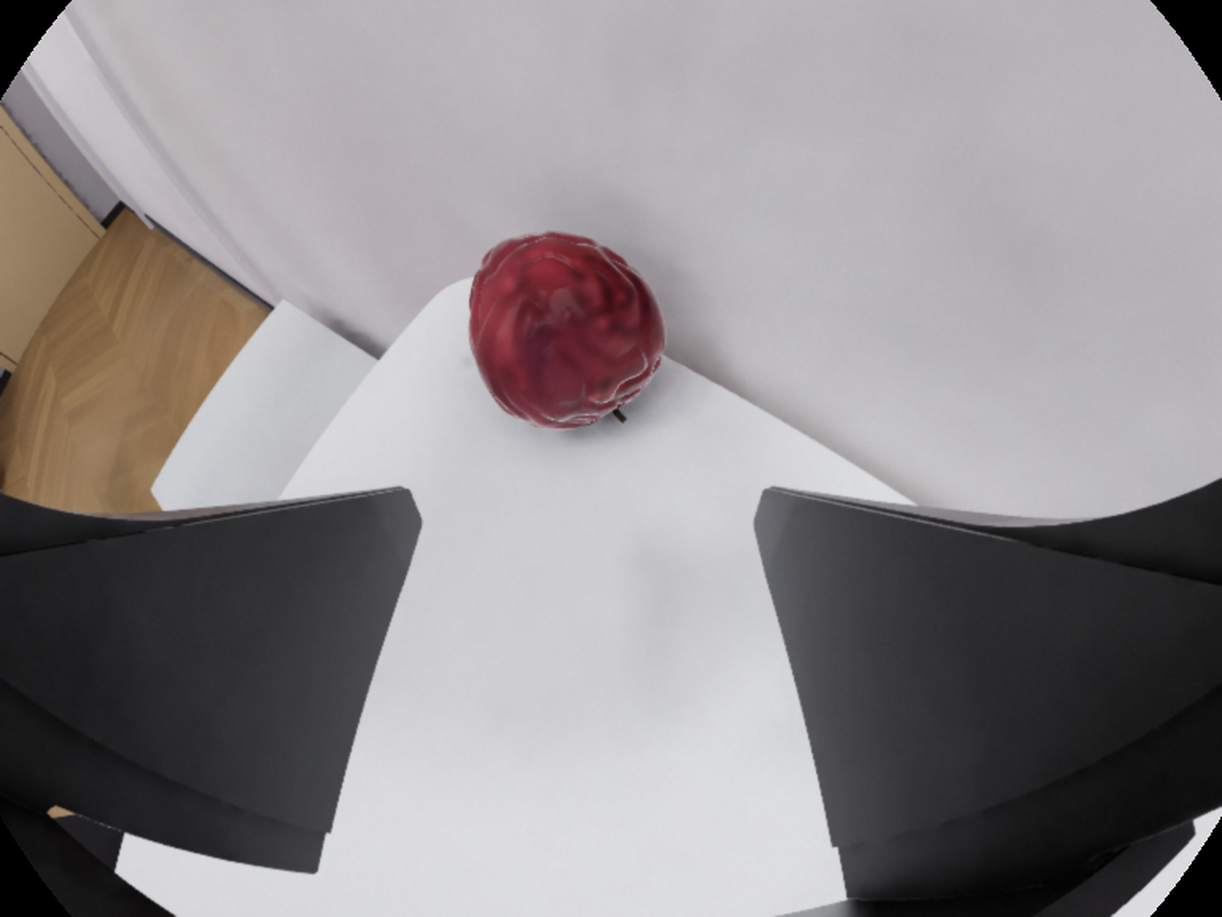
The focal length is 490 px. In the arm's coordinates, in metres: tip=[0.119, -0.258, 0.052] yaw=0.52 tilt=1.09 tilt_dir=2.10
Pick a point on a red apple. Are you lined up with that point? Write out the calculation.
Red apple: pixel (560, 328)
Where the gripper would land if it went straight down: (598, 558)
Error right in the image ≈ -0.010 m
Error up in the image ≈ 0.057 m
Image right, in the arm's axes = (cos(yaw), sin(yaw)) = (cos(0.52), sin(0.52)) = (0.868, 0.497)
Image up, in the arm's axes = (-sin(yaw), cos(yaw)) = (-0.497, 0.868)
Move = error right * image right + error up * image up = -0.010 * (0.868, 0.497) + 0.057 * (-0.497, 0.868) = (-0.037, 0.045) m
Goal = tip + move = (0.119, -0.258) + (-0.037, 0.045) = (0.082, -0.213) m
Length of the move = sqrt((-0.037)^2 + 0.045^2) = 0.058 m
Lined up (within 0.02 m)? 0.058 >= 0.02, so no
